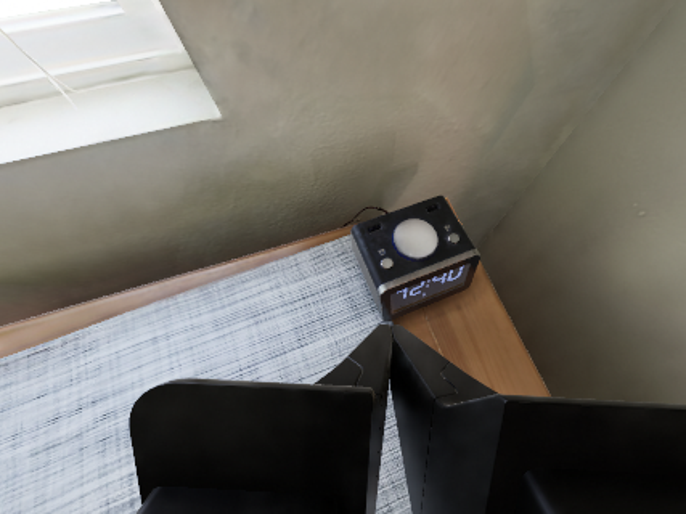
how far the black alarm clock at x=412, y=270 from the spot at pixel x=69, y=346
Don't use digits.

thirty-four centimetres

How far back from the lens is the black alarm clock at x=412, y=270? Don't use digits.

twenty-four centimetres

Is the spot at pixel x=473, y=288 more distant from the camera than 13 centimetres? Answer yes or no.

yes

